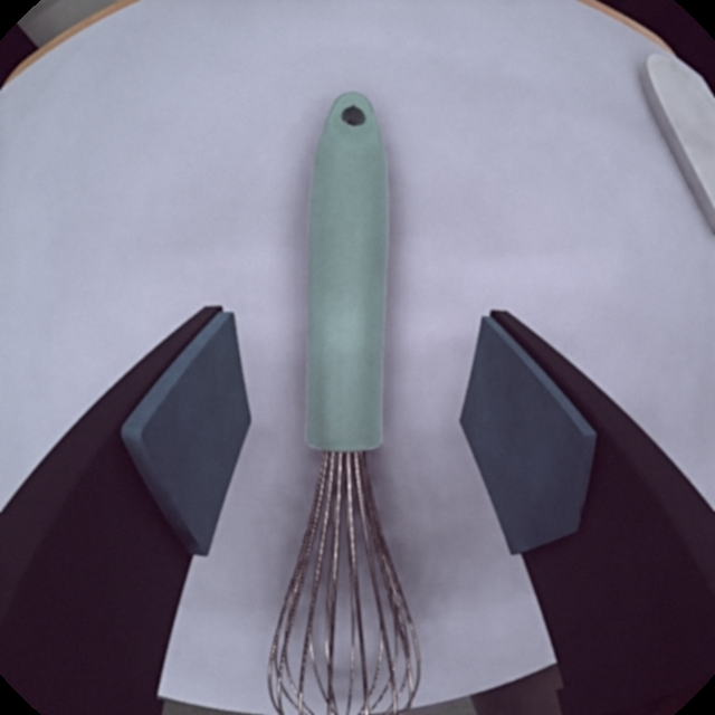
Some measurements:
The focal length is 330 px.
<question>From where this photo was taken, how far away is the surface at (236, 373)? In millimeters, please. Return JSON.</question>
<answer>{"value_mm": 65}</answer>
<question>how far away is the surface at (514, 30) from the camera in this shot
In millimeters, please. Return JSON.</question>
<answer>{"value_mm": 111}</answer>
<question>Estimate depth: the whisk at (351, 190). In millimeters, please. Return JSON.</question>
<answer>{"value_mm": 86}</answer>
